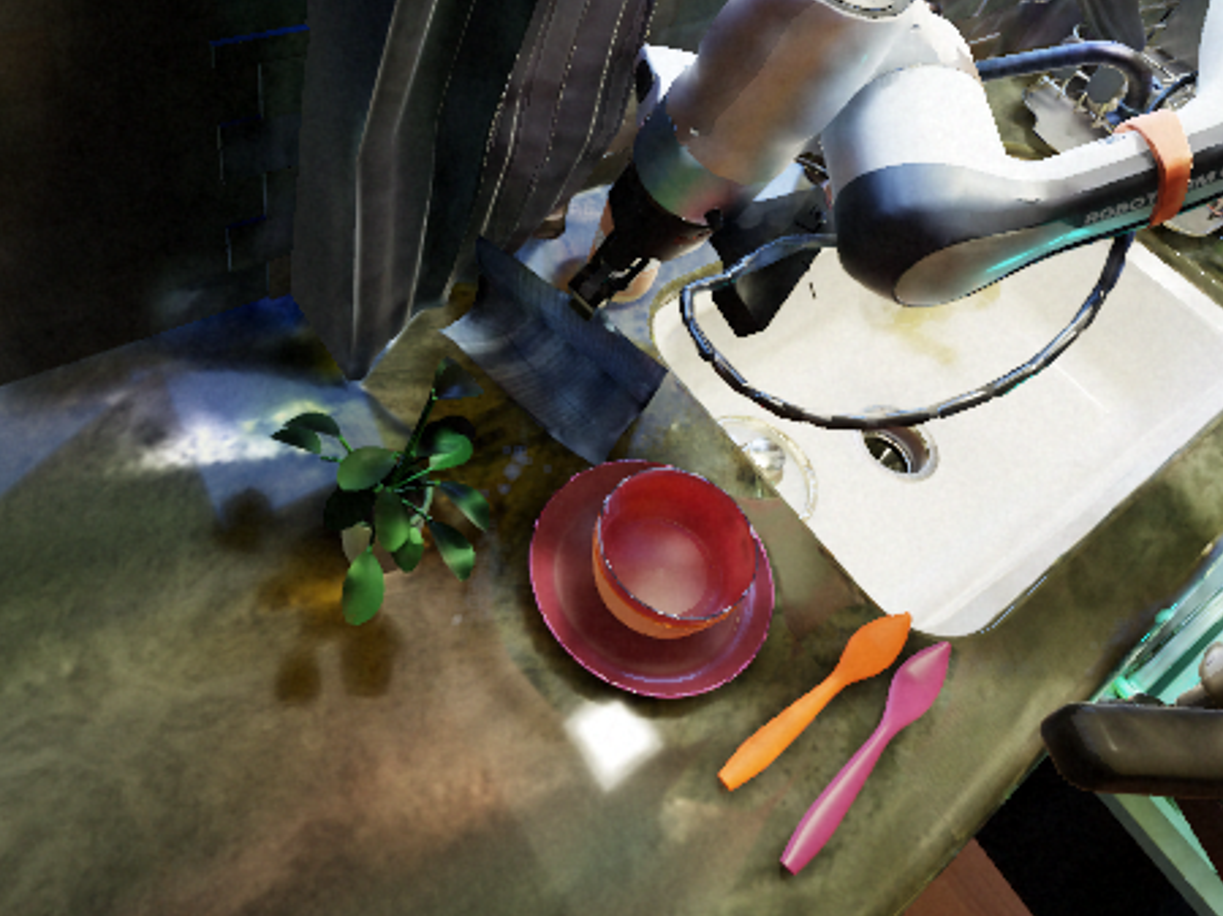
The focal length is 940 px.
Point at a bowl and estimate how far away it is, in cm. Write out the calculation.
Position in the image: (659, 531)
Opposite edges: (598, 546), (757, 546)
Size in pixels = 757 - 598 = 159 px
Physical size ~ 11.8 cm
Depth = focal length * physical size / size in pixels = 940 * 11.8 / 159 = 69.8 cm
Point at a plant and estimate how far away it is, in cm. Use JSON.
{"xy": [387, 501], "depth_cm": 60.9}
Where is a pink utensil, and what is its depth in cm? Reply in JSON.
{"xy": [922, 680], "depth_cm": 71.3}
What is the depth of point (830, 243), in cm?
62.1
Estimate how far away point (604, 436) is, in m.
0.797
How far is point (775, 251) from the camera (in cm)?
59.4
